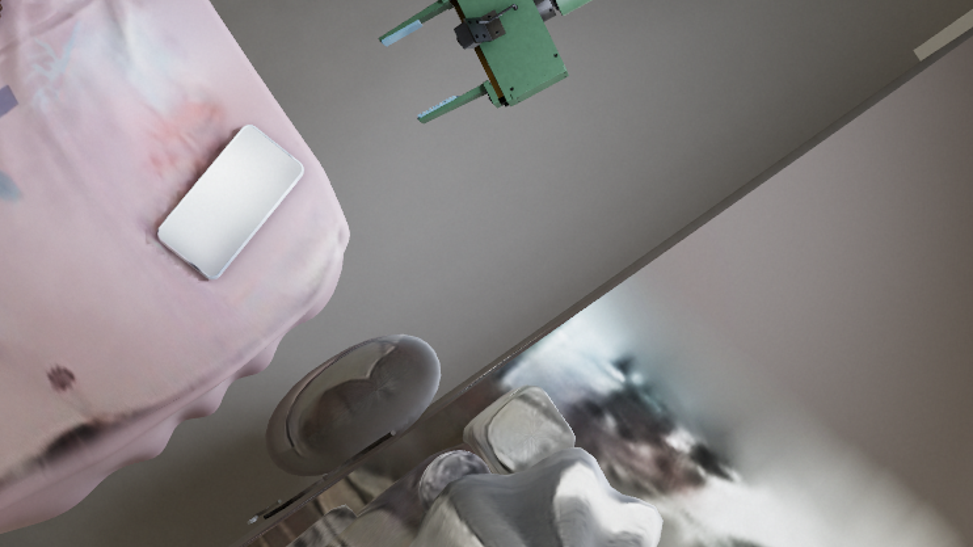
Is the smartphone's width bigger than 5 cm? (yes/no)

Yes.

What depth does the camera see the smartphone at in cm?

125

